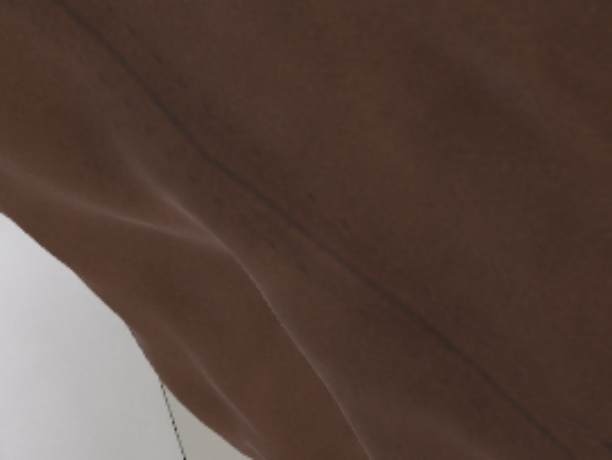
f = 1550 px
**distance camera the surface at 474,191
A rough figure will do. Use a full sentence.**
Measured from the camera, the surface at 474,191 is 0.11 m away.

**distance camera the surface at 309,388
A rough figure will do. Use a full sentence.**
Measured from the camera, the surface at 309,388 is 0.18 m away.

**distance camera the surface at 166,82
A rough figure will do. Use a full sentence.**
Measured from the camera, the surface at 166,82 is 0.13 m away.

**distance camera the surface at 604,386
A rough figure will do. Use a full sentence.**
Measured from the camera, the surface at 604,386 is 0.11 m away.

**distance camera the surface at 309,71
A rough figure will do. Use a full sentence.**
Measured from the camera, the surface at 309,71 is 0.12 m away.

**distance camera the surface at 177,10
A rough figure will do. Use a full sentence.**
Measured from the camera, the surface at 177,10 is 0.13 m away.

**Looking at this photo, what's the depth of the surface at 168,173? A rough figure will do. Tell me briefly.**
The camera depth at the surface at 168,173 is 0.14 m.

**Give the 3D distance separating the surface at 177,10 and the surface at 604,386. A rough figure will do. Use a full sentence.**
Taking depth into account, the surface at 177,10 and the surface at 604,386 are 0.05 m apart.

